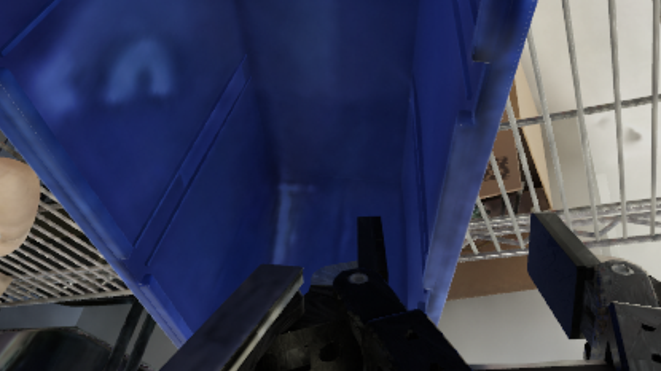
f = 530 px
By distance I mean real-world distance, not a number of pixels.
The vector from point (252,40) to point (402,8) has a length of 85 mm.
The distance from the camera to point (125,78) is 201 mm.
Measured from the camera, point (150,48) sits behind point (320,335) by 97 mm.
The real-world distance between point (113,132) and point (320,335) is approximately 125 mm.
The depth gap between point (540,228) and the farther point (402,8) is 104 mm.
